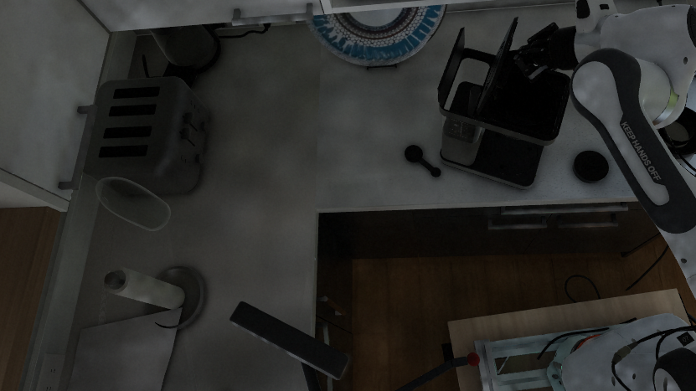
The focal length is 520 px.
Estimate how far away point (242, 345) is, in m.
1.32
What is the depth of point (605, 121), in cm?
70.1
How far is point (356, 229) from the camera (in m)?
1.74
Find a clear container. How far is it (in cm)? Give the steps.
Position in the image: (126, 197)
Edges: (123, 219), (141, 185)
Apparent size = √((141 - 123)² + (219 - 185)²) = 38 px
True size ≈ 9.6 cm
Depth = focal length · true size / apparent size = 520 · 9.6 / 38 = 131.4 cm
